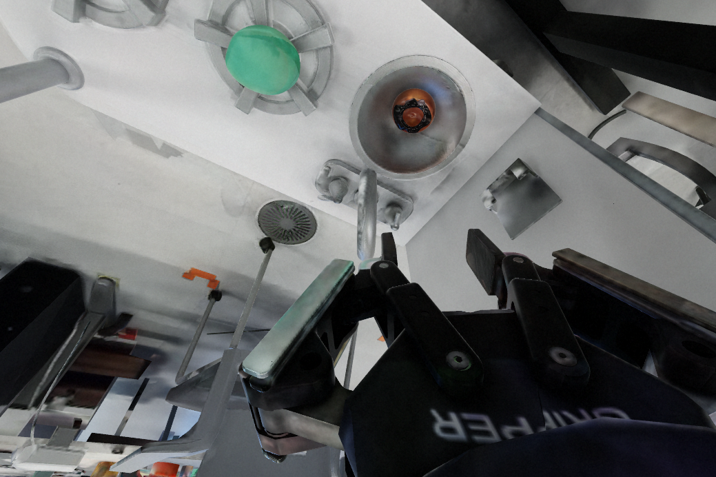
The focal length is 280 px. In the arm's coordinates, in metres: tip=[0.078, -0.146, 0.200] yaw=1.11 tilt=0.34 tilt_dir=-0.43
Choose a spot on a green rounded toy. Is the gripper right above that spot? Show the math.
Green rounded toy: pixel (251, 57)
Going straight down, the gripper lands at: (391, 99)
Error right in the picture ~ -0.136 m
Error up in the picture ~ 0.079 m
Picture right, in the arm's axes = (cos(yaw), sin(yaw)) = (cos(1.11), sin(1.11)) = (0.445, 0.896)
Picture up, in the arm's axes = (-sin(yaw), cos(yaw)) = (-0.896, 0.445)
Move = error right * picture right + error up * picture up = -0.136 * (0.445, 0.896) + 0.079 * (-0.896, 0.445) = (-0.131, -0.087) m
Goal = tip + move = (0.078, -0.146) + (-0.131, -0.087) = (-0.053, -0.233) m
Length of the move = sqrt((-0.131)**2 + (-0.087)**2) = 0.157 m
Lined up (within 0.02 m)? 0.157 >= 0.02, so no
